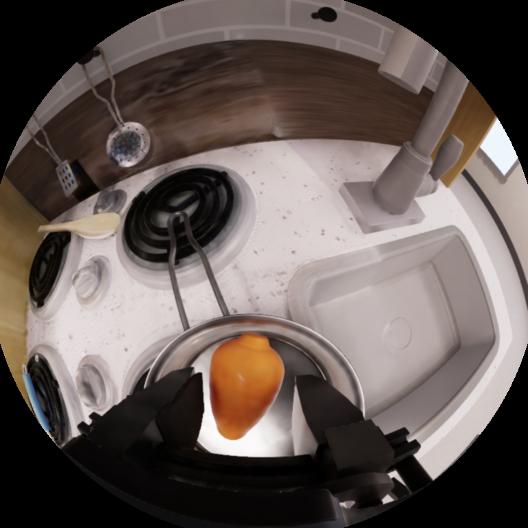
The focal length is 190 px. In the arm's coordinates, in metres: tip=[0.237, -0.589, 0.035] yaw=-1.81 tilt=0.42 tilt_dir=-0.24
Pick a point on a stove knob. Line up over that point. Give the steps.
Stove knob: pixel (89, 275)
Where the gripper would land: (249, 383)
Error right in the image ≈ -0.141 m
Error up in the image ≈ 0.060 m
Image right, in the arm's axes = (cos(yaw), sin(yaw)) = (cos(-1.81), sin(-1.81)) = (-0.237, -0.972)
Image up, in the arm's axes = (-sin(yaw), cos(yaw)) = (0.972, -0.237)
Move = error right × image right + error up × image up = -0.141 × (-0.237, -0.972) + 0.060 × (0.972, -0.237) = (0.092, 0.123) m
Goal = tip + move = (0.237, -0.589) + (0.092, 0.123) = (0.329, -0.466) m
Length of the move = √(0.092² + 0.123²) = 0.154 m
Already lined up (within 0.02 m)? 0.154 ≥ 0.02, so no
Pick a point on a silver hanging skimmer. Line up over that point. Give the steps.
Silver hanging skimmer: pixel (111, 151)
Where the gripper would land: (249, 383)
Error right in the image ≈ -0.157 m
Error up in the image ≈ 0.187 m
Image right, in the arm's axes = (cos(yaw), sin(yaw)) = (cos(-1.81), sin(-1.81)) = (-0.237, -0.972)
Image up, in the arm's axes = (-sin(yaw), cos(yaw)) = (0.972, -0.237)
Move = error right × image right + error up × image up = -0.157 × (-0.237, -0.972) + 0.187 × (0.972, -0.237) = (0.219, 0.108) m
Goal = tip + move = (0.237, -0.589) + (0.219, 0.108) = (0.456, -0.481) m
Length of the move = √(0.219² + 0.108²) = 0.244 m
Already lined up (within 0.02 m)? 0.244 ≥ 0.02, so no
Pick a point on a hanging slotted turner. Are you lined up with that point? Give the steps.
Hanging slotted turner: pixel (75, 185)
Where the gripper would land: (249, 383)
Error right in the image ≈ -0.223 m
Error up in the image ≈ 0.166 m
Image right, in the arm's axes = (cos(yaw), sin(yaw)) = (cos(-1.81), sin(-1.81)) = (-0.237, -0.972)
Image up, in the arm's axes = (-sin(yaw), cos(yaw)) = (0.972, -0.237)
Move = error right × image right + error up × image up = -0.223 × (-0.237, -0.972) + 0.166 × (0.972, -0.237) = (0.214, 0.177) m
Goal = tip + move = (0.237, -0.589) + (0.214, 0.177) = (0.451, -0.412) m
Length of the move = √(0.214² + 0.177²) = 0.278 m
Lined up (within 0.02 m)? 0.278 ≥ 0.02, so no
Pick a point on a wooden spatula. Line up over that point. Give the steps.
Wooden spatula: pixel (90, 223)
Where the gripper would land: (249, 383)
Error right in the image ≈ -0.184 m
Error up in the image ≈ 0.122 m
Image right, in the arm's axes = (cos(yaw), sin(yaw)) = (cos(-1.81), sin(-1.81)) = (-0.237, -0.972)
Image up, in the arm's axes = (-sin(yaw), cos(yaw)) = (0.972, -0.237)
Move = error right × image right + error up × image up = -0.184 × (-0.237, -0.972) + 0.122 × (0.972, -0.237) = (0.162, 0.150) m
Goal = tip + move = (0.237, -0.589) + (0.162, 0.150) = (0.399, -0.439) m
Length of the move = √(0.162² + 0.150²) = 0.221 m
Already lined up (within 0.02 m)? 0.221 ≥ 0.02, so no
